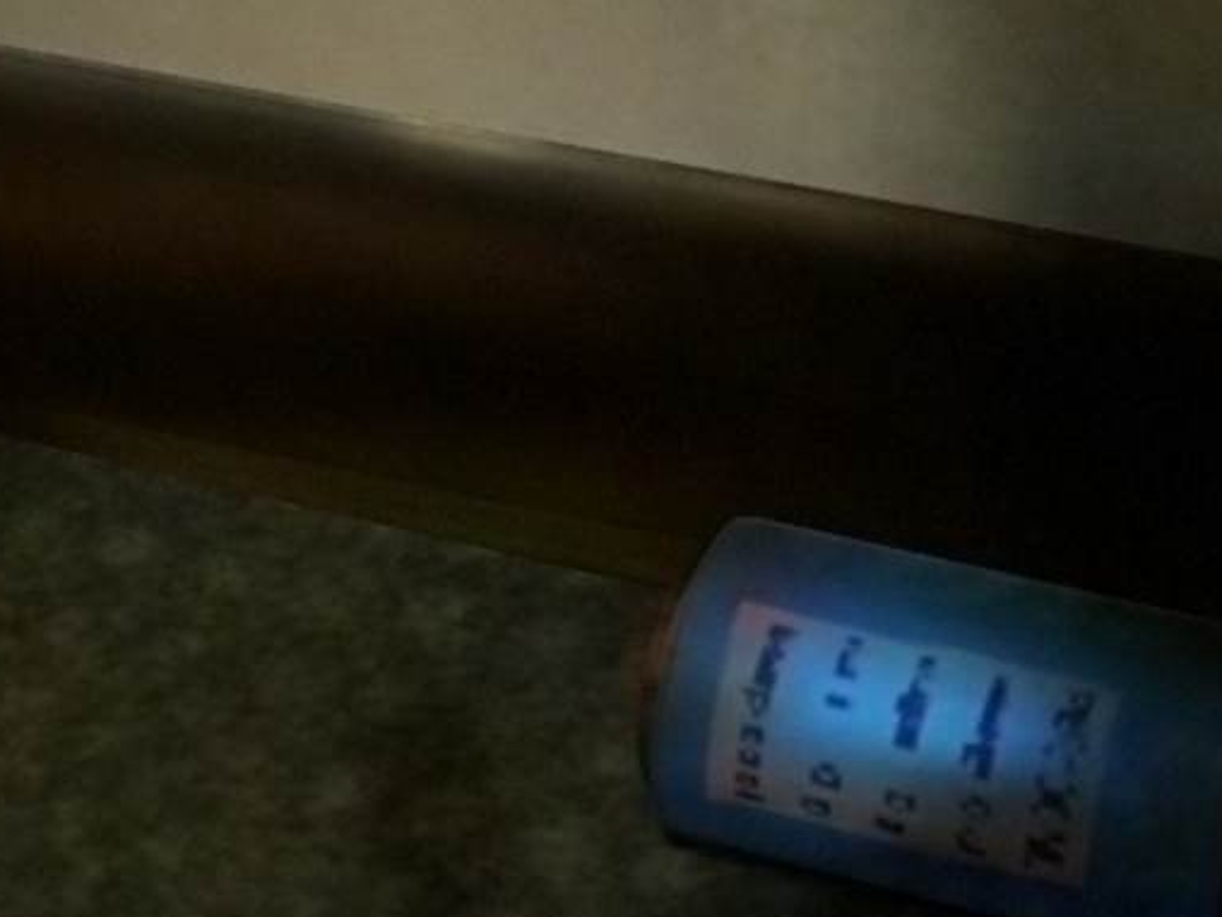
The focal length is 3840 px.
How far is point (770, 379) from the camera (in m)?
0.795
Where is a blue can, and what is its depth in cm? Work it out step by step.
Location: (855, 771)
Edge pixels: (927, 897), (1007, 575)
Span in pixels = sqrt((1007 - 927)**2 + (897 - 575)**2) = 332 px
Real span ~ 6.4 cm
Depth = focal length * real span / span in pixels = 3840 * 6.4 / 332 = 74.0 cm
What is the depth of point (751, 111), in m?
0.754
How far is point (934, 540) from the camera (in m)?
0.810
